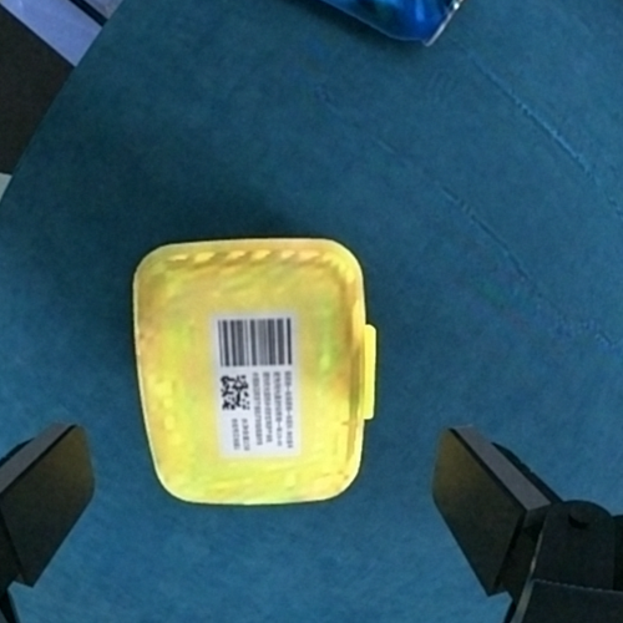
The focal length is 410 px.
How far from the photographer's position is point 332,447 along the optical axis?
126 millimetres

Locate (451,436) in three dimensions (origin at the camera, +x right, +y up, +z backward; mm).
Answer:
(32, -29, -87)

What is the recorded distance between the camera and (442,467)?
0.298 feet

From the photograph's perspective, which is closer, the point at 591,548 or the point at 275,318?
the point at 591,548

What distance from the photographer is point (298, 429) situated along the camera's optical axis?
123 millimetres

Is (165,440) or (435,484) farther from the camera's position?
(165,440)

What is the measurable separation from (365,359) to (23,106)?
393 millimetres

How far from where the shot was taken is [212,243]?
116 mm

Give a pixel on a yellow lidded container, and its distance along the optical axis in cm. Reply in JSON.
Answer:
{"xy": [217, 398], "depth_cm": 11.9}

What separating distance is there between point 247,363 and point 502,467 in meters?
0.07

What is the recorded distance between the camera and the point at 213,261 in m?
0.11

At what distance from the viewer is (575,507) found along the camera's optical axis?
5.2 cm

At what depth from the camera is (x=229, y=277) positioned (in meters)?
0.11

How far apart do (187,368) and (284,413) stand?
0.105 feet

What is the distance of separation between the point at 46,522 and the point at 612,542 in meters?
0.10

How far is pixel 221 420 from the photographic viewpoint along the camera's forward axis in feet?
0.40

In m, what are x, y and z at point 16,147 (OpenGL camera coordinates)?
(-0.307, 0.162, -0.322)

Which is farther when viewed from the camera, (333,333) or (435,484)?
(333,333)
